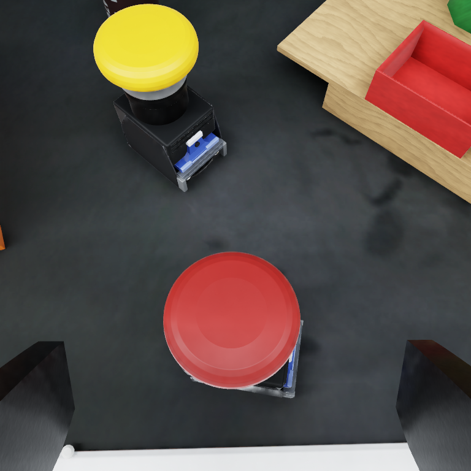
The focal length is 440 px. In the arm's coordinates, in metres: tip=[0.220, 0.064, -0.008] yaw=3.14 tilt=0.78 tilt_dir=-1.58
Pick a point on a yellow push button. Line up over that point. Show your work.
Yellow push button: pixel (160, 59)
Spot straight below the gripper: (235, 379)
Offset right in the image ≈ -0.027 m
Offset up in the image ≈ 0.110 m
Image right, in the arm's axes = (cos(yaw), sin(yaw)) = (cos(3.14), sin(3.14)) = (-1.000, 0.002)
Image up, in the arm's axes = (-sin(yaw), cos(yaw)) = (-0.002, -1.000)
Move = offset right · image right + offset up · image up = -0.027 · (-1.000, 0.002) + 0.110 · (-0.002, -1.000) = (0.027, -0.110) m
New position = tip + move = (0.220, 0.064) + (0.027, -0.110) = (0.247, -0.046) m
Distance to move = √(0.027² + (-0.110)²) = 0.113 m
Lined up already (within 0.02 m)? 0.113 ≥ 0.02, so no
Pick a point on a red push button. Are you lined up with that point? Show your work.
Red push button: pixel (208, 303)
Spot straight below the gripper: (235, 379)
Offset right in the image ≈ -0.008 m
Offset up in the image ≈ 0.020 m
Image right, in the arm's axes = (cos(yaw), sin(yaw)) = (cos(3.14), sin(3.14)) = (-1.000, 0.002)
Image up, in the arm's axes = (-sin(yaw), cos(yaw)) = (-0.002, -1.000)
Move = offset right · image right + offset up · image up = -0.008 · (-1.000, 0.002) + 0.020 · (-0.002, -1.000) = (0.008, -0.020) m
New position = tip + move = (0.220, 0.064) + (0.008, -0.020) = (0.228, 0.044) m
Distance to move = √(0.008² + (-0.020)²) = 0.022 m
Lined up (within 0.02 m)? 0.022 ≥ 0.02, so no
